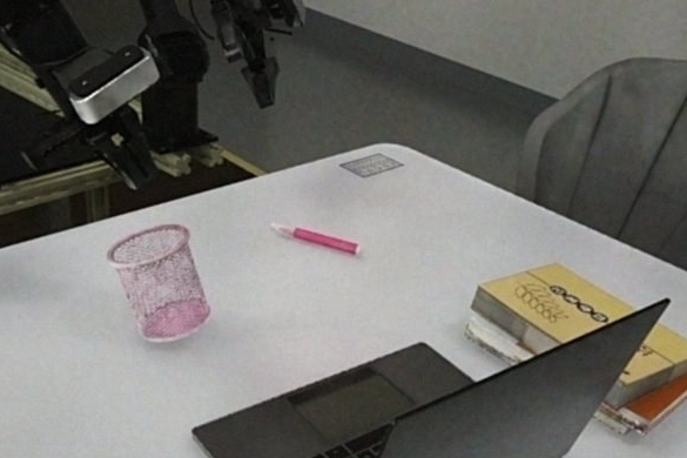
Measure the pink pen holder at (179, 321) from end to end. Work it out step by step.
Actual size ≈ 12.5 cm
Endpoints: (142, 229), (178, 338)
Size in pixels = √((178 − 142)² + (338 − 229)²) = 115 px
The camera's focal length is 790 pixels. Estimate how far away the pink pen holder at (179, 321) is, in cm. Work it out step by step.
Distance = focal length × actual size ÷ size in pixels = 790 × 12.5 ÷ 115 = 85.9 cm
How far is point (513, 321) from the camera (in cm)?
85.4
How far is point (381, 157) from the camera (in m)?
1.348
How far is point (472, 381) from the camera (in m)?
0.832
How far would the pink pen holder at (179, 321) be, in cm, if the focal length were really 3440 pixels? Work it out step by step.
Distance = focal length × actual size ÷ size in pixels = 3440 × 12.5 ÷ 115 = 373.9 cm
